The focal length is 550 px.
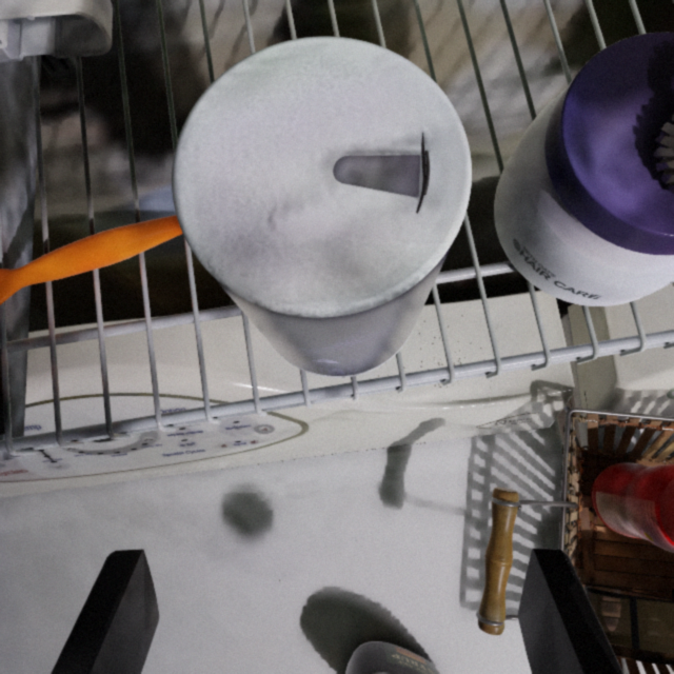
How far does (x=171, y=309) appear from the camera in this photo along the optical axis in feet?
3.832

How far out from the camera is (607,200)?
0.684ft

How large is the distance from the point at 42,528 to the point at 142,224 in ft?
1.403

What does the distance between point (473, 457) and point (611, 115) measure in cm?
41.9

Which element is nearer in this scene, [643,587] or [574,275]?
[574,275]

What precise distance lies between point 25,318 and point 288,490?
0.332 metres

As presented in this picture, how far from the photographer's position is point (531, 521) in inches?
22.17

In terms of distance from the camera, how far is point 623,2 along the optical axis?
505 mm

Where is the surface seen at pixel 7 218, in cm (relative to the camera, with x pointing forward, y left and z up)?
(31.4, 18.8, 6.8)

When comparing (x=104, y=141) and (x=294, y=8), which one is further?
(x=104, y=141)

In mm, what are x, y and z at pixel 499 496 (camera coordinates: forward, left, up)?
(434, -128, -126)

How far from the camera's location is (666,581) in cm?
53.2

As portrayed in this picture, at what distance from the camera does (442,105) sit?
15.6 centimetres

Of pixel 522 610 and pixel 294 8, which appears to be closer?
pixel 522 610

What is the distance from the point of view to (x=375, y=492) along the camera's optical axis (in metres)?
0.570

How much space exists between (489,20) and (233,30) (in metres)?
0.229

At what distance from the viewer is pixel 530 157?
242 millimetres
